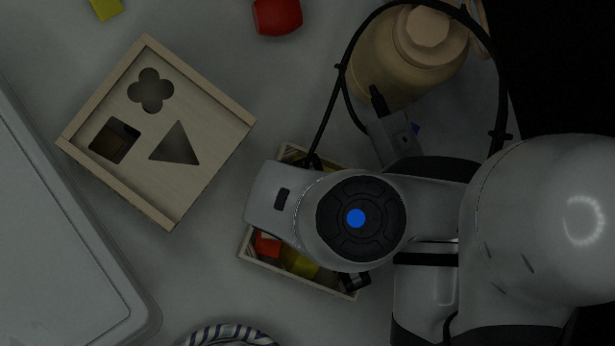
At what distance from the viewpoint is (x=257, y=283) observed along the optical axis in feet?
4.290

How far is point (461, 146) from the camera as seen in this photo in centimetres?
134.5

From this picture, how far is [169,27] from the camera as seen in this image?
4.316ft

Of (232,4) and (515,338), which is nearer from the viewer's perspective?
(515,338)

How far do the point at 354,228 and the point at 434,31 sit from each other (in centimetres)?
22.3

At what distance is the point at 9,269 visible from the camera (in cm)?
115.1

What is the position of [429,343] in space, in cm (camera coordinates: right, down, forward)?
(9.7, 13.7, 97.1)

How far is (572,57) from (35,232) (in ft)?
4.120

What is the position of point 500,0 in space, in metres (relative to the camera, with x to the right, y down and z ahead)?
(0.339, -0.304, 2.137)

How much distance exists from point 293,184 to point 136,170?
170mm

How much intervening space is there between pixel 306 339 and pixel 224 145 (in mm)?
254

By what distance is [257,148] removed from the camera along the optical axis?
1.318 metres

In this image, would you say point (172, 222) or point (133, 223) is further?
point (133, 223)

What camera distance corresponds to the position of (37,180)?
1.159 meters

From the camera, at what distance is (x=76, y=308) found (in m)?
1.153

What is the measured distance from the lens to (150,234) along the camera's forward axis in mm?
1298

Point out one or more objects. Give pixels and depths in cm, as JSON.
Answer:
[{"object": "wooden shape sorter cube", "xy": [184, 144], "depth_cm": 130.3}, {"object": "plastic bin", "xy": [136, 338], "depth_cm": 117.1}]

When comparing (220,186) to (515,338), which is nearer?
(515,338)
